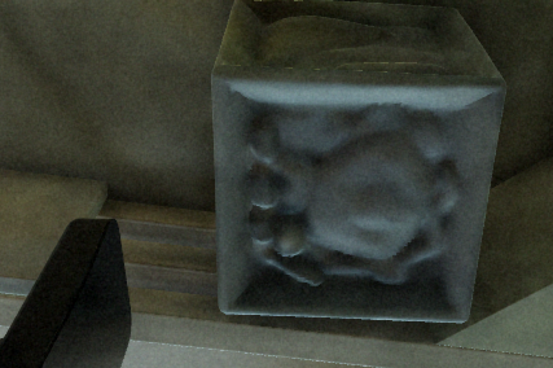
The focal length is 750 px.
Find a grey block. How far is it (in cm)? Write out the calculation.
Pixel: (324, 108)
Opposite edges: (213, 154), (493, 165)
Size in the image = √((493 - 213)² + (165 - 154)²) = 280 px
Physical size ≈ 5.4 cm
Distance = focal length · physical size / size in the image = 750 · 5.4 / 280 = 14.5 cm
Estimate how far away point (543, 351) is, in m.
0.170
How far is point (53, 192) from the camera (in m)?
0.196
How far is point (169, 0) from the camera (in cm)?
18.2
